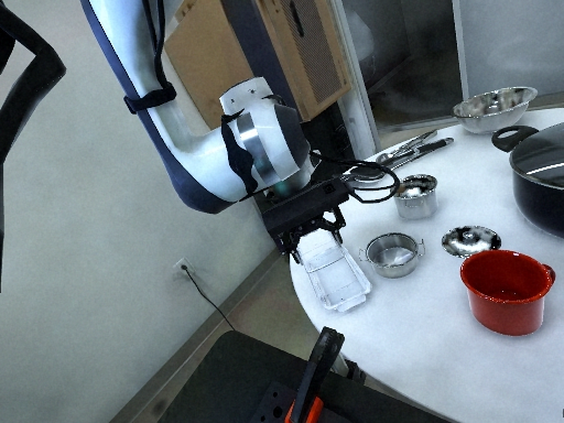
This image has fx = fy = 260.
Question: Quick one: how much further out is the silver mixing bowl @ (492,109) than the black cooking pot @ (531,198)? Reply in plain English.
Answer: The silver mixing bowl @ (492,109) is farther by 40.4 cm.

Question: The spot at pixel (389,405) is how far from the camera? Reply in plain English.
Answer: The camera is 25.6 cm from the spot at pixel (389,405).

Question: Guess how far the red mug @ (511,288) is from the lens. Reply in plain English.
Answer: Its depth is about 39.4 cm.

